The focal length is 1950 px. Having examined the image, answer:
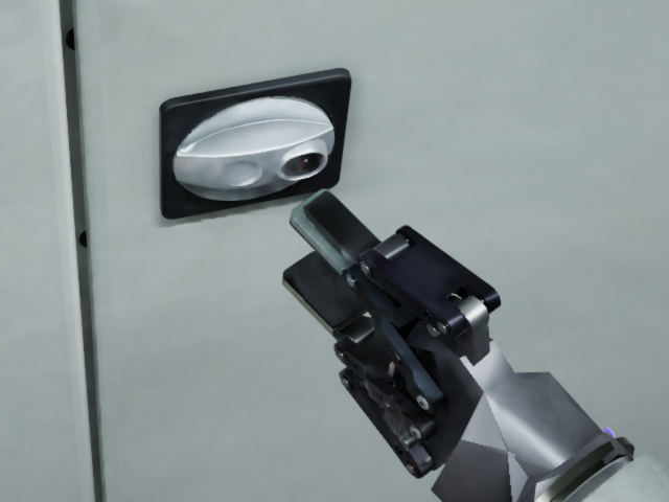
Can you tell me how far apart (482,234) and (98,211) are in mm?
216

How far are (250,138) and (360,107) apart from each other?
54 millimetres

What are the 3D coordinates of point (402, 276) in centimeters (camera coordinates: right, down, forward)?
(2.7, 1.0, 77.6)

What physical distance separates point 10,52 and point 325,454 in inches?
17.57

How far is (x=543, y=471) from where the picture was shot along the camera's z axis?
76.5 cm

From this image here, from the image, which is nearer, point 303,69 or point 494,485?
point 494,485

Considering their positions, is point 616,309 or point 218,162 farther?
point 616,309

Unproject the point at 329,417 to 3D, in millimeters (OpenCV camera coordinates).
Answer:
(-3, 96, 1127)

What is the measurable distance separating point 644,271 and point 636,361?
0.346 ft

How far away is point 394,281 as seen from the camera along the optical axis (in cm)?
77.6

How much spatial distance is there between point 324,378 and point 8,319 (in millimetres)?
209

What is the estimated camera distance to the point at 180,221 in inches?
36.14

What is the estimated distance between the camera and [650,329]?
45.03 inches

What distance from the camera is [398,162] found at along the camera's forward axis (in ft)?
3.046

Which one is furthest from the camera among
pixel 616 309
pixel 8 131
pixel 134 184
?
pixel 616 309

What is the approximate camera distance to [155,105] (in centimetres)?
83.9

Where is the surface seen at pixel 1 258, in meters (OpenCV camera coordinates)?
(-0.154, 0.004, 0.904)

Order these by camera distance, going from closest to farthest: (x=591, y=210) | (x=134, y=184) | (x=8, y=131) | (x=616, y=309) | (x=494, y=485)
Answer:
(x=494, y=485), (x=8, y=131), (x=134, y=184), (x=591, y=210), (x=616, y=309)

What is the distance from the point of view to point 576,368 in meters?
1.160

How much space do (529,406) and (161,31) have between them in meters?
0.214

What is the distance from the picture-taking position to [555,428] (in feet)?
2.537

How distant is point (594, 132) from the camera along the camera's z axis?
3.126 ft
